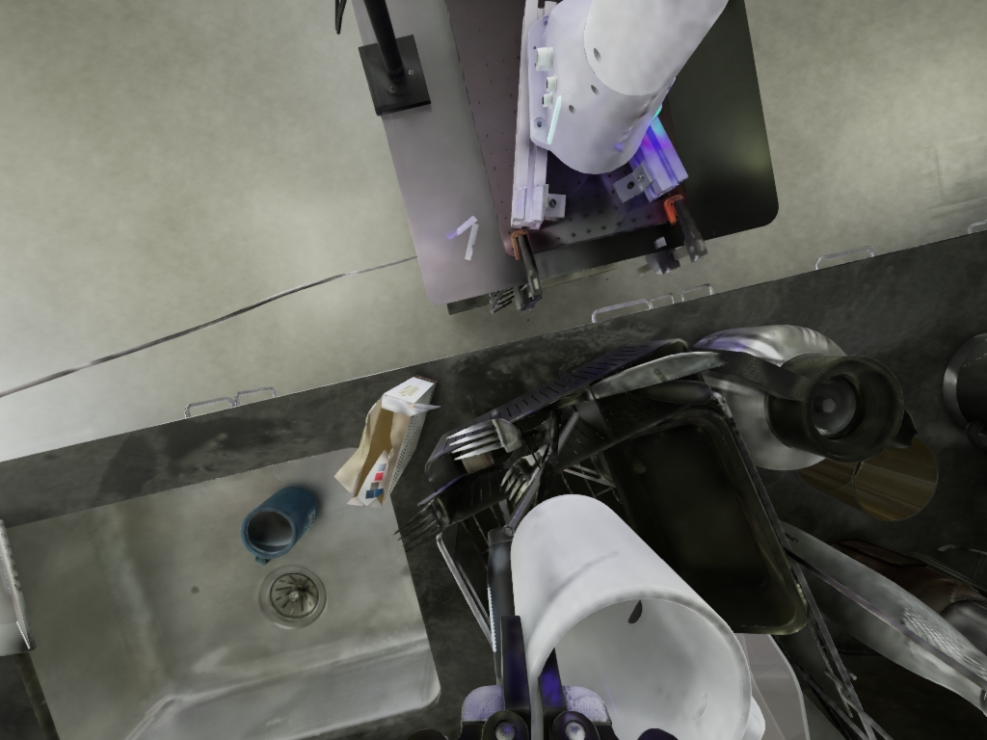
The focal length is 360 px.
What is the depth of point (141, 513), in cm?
61.0
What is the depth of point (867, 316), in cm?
49.0
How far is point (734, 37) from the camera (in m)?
0.571
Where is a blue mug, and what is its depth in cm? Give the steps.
Position in the image: (293, 503)
Edges: (263, 502), (295, 543)
Apparent span = √((295 − 263)² + (543 − 502)²) = 52 px
Actual span ≈ 8.1 cm
Distance from the camera = focal length × actual span / apparent span = 360 × 8.1 / 52 = 56.1 cm
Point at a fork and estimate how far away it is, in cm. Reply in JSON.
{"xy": [444, 509], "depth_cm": 31.6}
